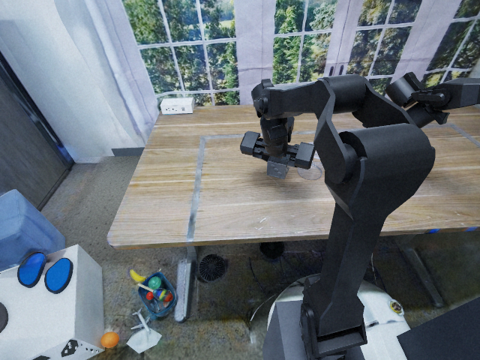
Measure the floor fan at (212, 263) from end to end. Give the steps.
Physical size ≈ 15.9 cm
Opposite edges: (212, 254), (212, 281)
Apparent size = 281 - 254 = 27 px
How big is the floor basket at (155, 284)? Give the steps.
Physical size ≈ 22.3 cm
Opposite edges: (147, 278), (169, 313)
Apparent size = √((169 - 147)² + (313 - 278)²) = 41 px
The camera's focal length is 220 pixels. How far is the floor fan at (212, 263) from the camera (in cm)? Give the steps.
Depth = focal length × physical size / apparent size = 220 × 15.9 / 27 = 129.6 cm
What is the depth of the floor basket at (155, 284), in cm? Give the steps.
Depth = focal length × physical size / apparent size = 220 × 22.3 / 41 = 119.7 cm
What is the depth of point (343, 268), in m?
0.263
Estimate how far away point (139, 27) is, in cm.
84.0
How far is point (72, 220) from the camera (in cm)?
165.7
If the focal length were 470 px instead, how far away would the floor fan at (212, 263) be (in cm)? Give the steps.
Depth = focal length × physical size / apparent size = 470 × 15.9 / 27 = 276.8 cm
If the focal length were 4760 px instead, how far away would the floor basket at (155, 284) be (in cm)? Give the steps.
Depth = focal length × physical size / apparent size = 4760 × 22.3 / 41 = 2589.0 cm
